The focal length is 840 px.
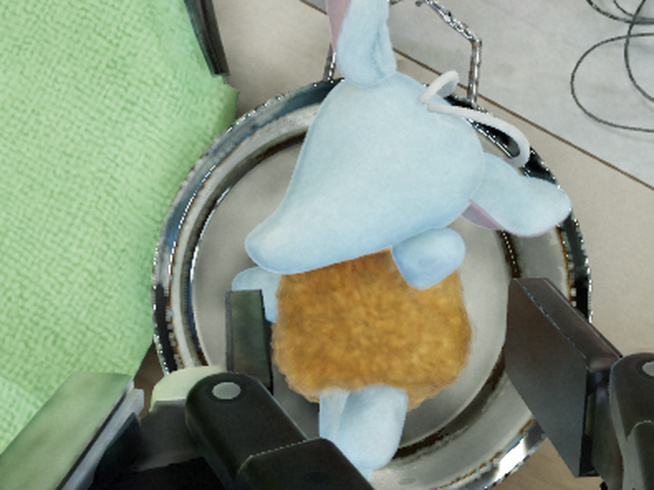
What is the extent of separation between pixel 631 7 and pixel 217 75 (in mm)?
884

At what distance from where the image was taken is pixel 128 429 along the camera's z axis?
0.371 ft

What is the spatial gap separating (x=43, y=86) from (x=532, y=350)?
0.14 meters

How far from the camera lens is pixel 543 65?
965 mm

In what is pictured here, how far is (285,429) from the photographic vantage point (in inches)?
4.47

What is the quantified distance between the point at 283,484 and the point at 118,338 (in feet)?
0.41

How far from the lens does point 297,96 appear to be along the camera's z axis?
19.2 centimetres

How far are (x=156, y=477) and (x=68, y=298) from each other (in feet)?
0.34

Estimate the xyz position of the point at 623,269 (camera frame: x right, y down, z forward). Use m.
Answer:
(0.077, 0.006, 0.232)

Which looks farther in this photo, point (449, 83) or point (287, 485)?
point (449, 83)

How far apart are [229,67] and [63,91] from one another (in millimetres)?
44

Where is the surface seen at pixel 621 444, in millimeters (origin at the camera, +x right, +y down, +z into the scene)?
(39, 26, 118)

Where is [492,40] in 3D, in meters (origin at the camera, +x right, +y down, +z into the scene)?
(0.183, -0.229, 0.959)

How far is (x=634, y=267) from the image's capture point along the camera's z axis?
0.23m

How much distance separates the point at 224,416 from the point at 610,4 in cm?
96.8

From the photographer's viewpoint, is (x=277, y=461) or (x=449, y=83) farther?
(x=449, y=83)

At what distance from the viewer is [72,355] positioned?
0.686 ft

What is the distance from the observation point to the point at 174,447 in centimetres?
12.0

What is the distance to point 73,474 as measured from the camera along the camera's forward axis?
0.10 m

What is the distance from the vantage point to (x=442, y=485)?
194mm
